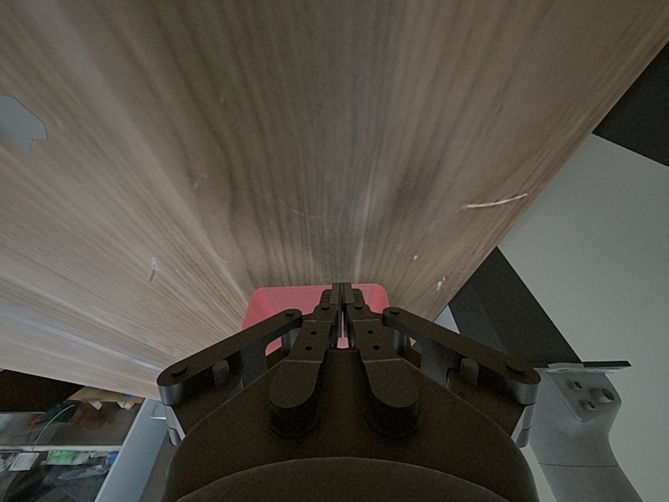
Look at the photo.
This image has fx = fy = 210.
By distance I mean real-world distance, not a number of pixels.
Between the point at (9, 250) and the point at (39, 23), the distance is 0.172 metres.
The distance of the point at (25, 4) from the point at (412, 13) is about 0.121 metres.
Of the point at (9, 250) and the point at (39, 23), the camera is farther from the point at (9, 250).
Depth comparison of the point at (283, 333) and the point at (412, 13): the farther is the point at (283, 333).
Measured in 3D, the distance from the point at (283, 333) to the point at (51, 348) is 0.449 metres.
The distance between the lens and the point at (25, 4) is 0.064 metres.
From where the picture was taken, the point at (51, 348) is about 0.301 metres away.
